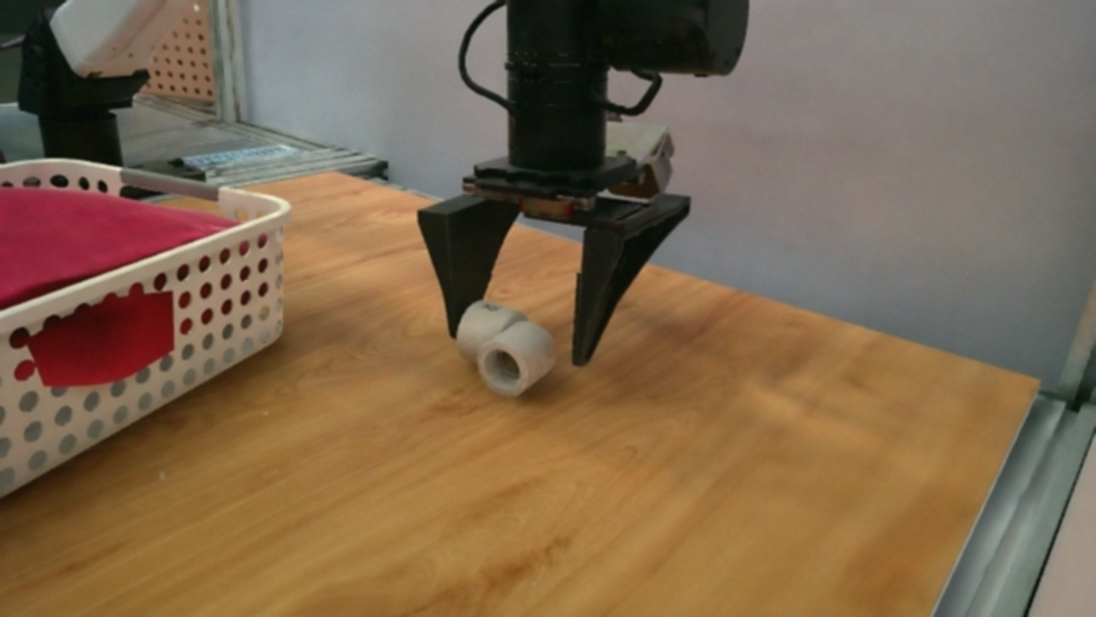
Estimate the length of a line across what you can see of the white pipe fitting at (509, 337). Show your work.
True span ~ 4.0 cm
Edge pixels: (478, 367), (529, 320)
Apparent span = sqrt((529 - 478)**2 + (367 - 320)**2) = 69 px
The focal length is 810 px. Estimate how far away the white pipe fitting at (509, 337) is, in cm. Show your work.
Distance = focal length * true span / apparent span = 810 * 4.0 / 69 = 47.0 cm
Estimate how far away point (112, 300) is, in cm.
36.9
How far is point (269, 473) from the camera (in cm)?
37.6
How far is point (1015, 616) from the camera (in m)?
0.344
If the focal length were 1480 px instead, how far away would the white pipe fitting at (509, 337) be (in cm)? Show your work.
Distance = focal length * true span / apparent span = 1480 * 4.0 / 69 = 85.8 cm
